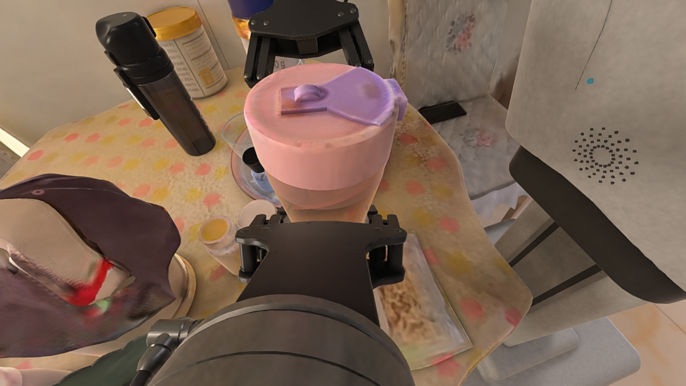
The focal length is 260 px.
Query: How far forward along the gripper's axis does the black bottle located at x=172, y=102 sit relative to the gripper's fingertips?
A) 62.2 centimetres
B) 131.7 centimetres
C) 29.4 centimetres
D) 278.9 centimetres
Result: C) 29.4 centimetres
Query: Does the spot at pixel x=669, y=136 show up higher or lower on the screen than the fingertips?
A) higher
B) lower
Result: A) higher
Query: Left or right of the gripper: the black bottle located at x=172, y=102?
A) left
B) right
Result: A) left
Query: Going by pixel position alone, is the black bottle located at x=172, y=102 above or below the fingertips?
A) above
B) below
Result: A) above
